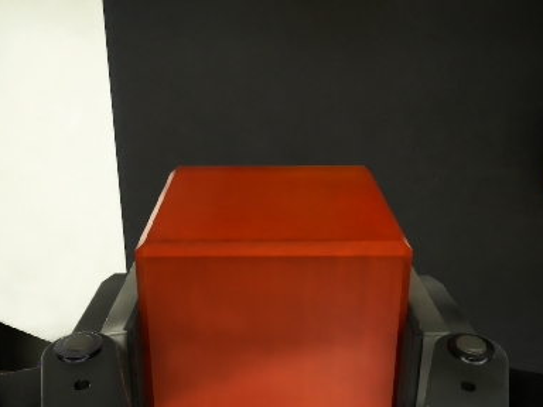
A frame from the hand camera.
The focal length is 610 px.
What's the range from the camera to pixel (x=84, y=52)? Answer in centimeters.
26 centimeters.
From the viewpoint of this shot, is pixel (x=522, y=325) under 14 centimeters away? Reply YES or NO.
NO
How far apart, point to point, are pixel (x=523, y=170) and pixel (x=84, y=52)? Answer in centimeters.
Looks like 20 centimeters.
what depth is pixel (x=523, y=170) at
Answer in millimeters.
Around 271 millimeters.
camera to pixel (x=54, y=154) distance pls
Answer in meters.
It's roughly 0.27 meters from the lens.
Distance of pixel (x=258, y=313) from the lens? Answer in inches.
Pixel (x=258, y=313) sits about 4 inches away.
